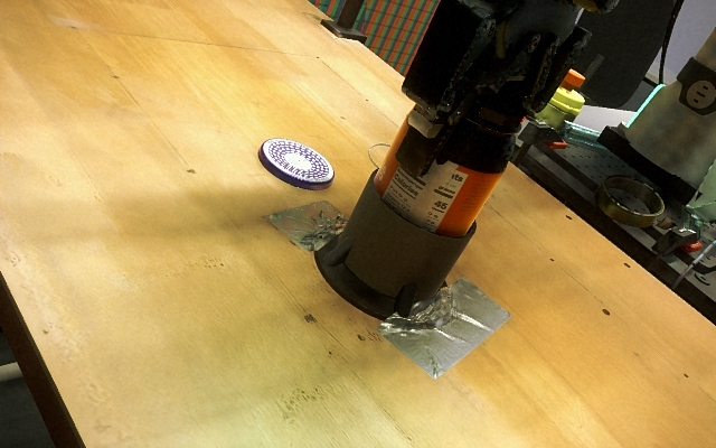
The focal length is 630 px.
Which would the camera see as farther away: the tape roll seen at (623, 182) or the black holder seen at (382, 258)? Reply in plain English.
I think the tape roll.
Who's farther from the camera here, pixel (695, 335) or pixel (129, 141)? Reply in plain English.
That's pixel (695, 335).
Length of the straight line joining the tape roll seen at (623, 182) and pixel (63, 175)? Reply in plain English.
~28.2 in
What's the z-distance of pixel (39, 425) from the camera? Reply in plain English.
Roughly 46.6 in from the viewpoint.
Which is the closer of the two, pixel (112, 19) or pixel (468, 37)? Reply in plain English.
Pixel (468, 37) is in front.
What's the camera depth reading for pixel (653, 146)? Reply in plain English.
35.4 in, roughly.
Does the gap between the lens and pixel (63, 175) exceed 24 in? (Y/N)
N.
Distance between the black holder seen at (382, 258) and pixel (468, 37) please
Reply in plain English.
Roughly 6.1 in.
